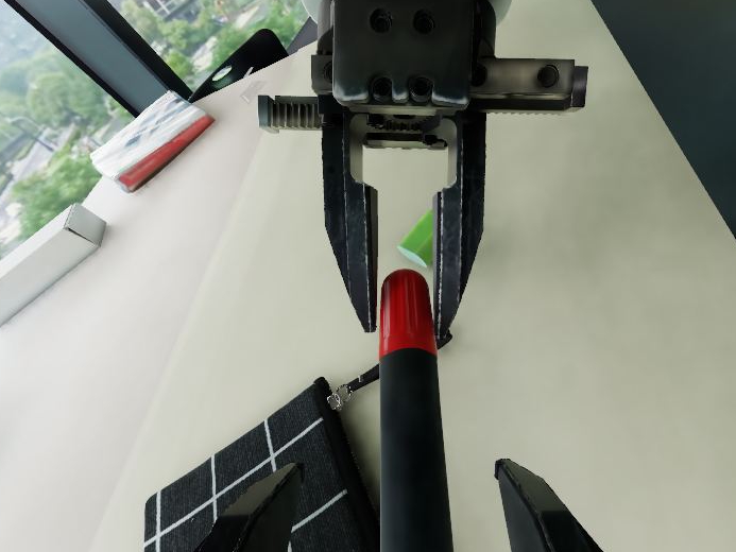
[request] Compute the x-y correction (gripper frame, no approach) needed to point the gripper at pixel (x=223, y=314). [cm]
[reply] left: 16cm; down: 4cm
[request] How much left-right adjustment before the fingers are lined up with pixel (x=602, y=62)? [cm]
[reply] right: 15cm
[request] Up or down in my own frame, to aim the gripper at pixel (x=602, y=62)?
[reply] up
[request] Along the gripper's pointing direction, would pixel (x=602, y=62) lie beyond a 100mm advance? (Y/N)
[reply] Y
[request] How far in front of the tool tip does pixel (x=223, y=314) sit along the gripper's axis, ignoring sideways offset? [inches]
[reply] 9in
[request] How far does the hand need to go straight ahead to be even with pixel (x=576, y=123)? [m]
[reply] 0.21m
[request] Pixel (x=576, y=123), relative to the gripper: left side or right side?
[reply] right
